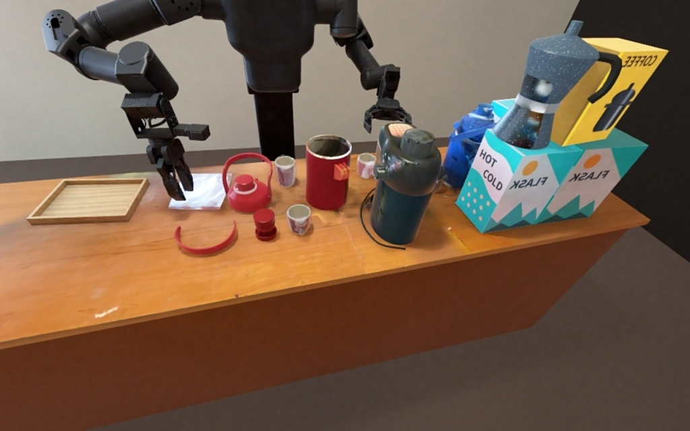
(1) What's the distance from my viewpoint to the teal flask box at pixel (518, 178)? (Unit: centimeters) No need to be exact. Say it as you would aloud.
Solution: Seventy-nine centimetres
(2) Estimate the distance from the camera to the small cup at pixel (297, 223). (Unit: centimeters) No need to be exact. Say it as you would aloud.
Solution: Eighty-one centimetres
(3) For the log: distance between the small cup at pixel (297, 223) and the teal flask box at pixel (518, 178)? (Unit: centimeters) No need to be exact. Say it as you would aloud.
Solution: Sixty centimetres
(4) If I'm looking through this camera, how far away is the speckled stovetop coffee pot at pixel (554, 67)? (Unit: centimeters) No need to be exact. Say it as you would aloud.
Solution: Sixty-five centimetres
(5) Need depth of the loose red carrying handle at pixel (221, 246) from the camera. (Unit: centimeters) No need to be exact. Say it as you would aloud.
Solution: Seventy-nine centimetres
